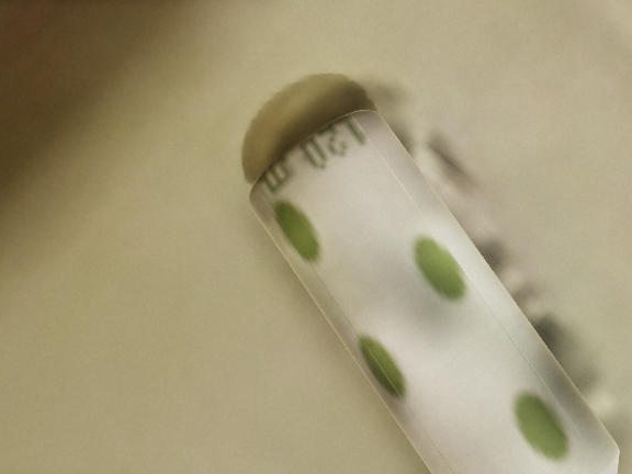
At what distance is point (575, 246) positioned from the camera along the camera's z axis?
224 millimetres

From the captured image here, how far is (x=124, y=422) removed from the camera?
0.757 feet

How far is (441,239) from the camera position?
0.195 meters

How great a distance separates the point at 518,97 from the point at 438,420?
87 mm

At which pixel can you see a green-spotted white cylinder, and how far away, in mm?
(405, 307), 190 mm

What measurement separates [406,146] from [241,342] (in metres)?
0.064

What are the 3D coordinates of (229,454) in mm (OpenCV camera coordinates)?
(-21, 53, 227)

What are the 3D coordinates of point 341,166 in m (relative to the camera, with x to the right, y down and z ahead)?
(0.005, -0.015, 0.195)

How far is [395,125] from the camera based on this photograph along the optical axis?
23.2 centimetres

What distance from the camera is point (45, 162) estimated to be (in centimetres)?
24.1

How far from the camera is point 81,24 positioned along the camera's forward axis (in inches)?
9.62

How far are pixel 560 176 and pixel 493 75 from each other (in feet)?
0.100

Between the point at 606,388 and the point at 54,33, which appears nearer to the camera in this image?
the point at 606,388

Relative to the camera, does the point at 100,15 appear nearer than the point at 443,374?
No

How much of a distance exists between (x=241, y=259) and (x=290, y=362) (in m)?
0.028

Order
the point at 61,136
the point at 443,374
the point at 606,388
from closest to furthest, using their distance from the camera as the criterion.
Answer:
the point at 443,374
the point at 606,388
the point at 61,136

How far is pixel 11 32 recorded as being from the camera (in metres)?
0.246

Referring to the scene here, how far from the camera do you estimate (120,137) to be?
0.786 feet
